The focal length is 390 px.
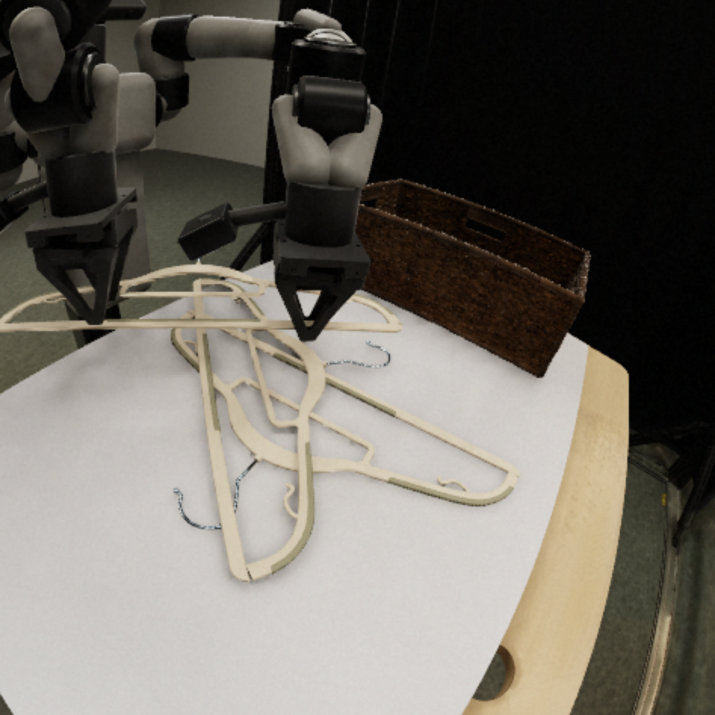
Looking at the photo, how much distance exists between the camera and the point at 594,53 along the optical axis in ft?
3.290

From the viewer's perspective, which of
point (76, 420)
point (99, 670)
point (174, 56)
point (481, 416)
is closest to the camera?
point (99, 670)

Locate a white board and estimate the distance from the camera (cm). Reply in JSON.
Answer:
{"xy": [328, 682], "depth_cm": 18.6}

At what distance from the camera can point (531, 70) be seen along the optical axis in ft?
3.936

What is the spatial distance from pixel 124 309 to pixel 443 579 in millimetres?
1721

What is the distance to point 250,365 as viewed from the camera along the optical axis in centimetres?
40.9

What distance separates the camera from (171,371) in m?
0.380

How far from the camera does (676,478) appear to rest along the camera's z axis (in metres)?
1.202

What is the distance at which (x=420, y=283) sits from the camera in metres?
0.522

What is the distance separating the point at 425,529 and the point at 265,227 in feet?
5.526

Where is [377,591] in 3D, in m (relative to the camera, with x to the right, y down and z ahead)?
(0.017, 0.164, 0.243)

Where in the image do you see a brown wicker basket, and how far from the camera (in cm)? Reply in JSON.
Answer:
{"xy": [411, 274], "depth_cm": 52.2}

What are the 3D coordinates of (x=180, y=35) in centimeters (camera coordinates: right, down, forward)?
(-25.9, -51.1, 42.7)

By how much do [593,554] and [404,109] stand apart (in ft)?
6.078

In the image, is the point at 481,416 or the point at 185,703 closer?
the point at 185,703

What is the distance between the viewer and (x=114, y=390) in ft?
1.122

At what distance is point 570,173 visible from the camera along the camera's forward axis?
4.227 ft

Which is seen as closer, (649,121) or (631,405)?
(649,121)

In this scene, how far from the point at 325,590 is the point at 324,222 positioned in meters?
0.260
